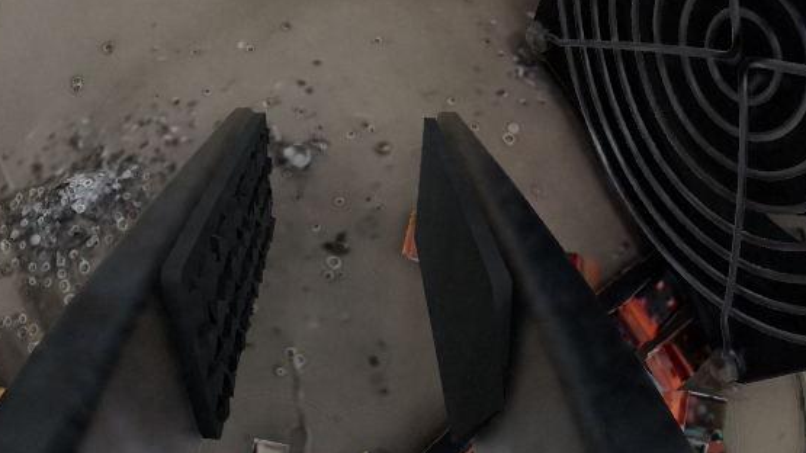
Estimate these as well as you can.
How much should the claw move across and up or down to aim at point 452,93? Use centimetres.
2.9 to the right, then 0.3 up
How much should the claw move across and up or down to aim at point 298,68? Use centimetres.
1.4 to the left, then 0.9 up
Is the gripper more to the left than point 79,177 is?
No.
Report the depth value at point 79,177. Use centimetres. Just the number.
11.8
how far forward must the claw go to be level with point 298,68
Use centimetres. Just the number.
5.5
